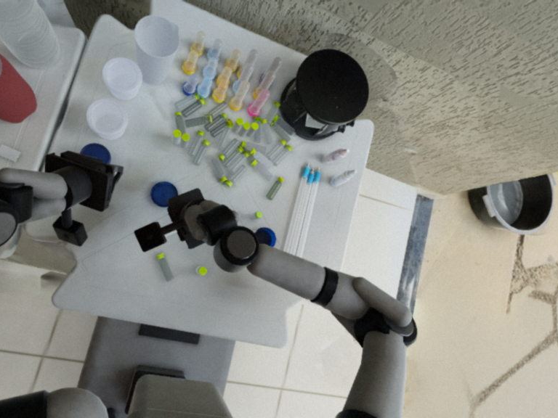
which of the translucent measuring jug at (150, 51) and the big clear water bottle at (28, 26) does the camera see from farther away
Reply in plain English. Of the translucent measuring jug at (150, 51) and the big clear water bottle at (28, 26), the one farther from the camera is the translucent measuring jug.
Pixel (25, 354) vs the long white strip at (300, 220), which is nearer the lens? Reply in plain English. Looking at pixel (25, 354) and the long white strip at (300, 220), what sits nearer the lens is the long white strip at (300, 220).
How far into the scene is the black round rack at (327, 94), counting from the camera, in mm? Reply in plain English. The camera is separated from the black round rack at (327, 94) by 926 mm.
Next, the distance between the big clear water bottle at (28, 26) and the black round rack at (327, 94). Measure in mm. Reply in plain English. The distance of the big clear water bottle at (28, 26) from the black round rack at (327, 94) is about 601 mm.
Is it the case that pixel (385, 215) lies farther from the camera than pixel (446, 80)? Yes
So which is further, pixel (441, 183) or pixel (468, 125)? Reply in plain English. Between pixel (441, 183) and pixel (468, 125), the more distant from the lens is pixel (441, 183).
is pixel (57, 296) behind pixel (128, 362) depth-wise No
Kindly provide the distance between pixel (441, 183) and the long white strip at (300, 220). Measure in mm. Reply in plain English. The Euclidean distance from pixel (441, 183) to the long white strip at (300, 220) measures 1081 mm.
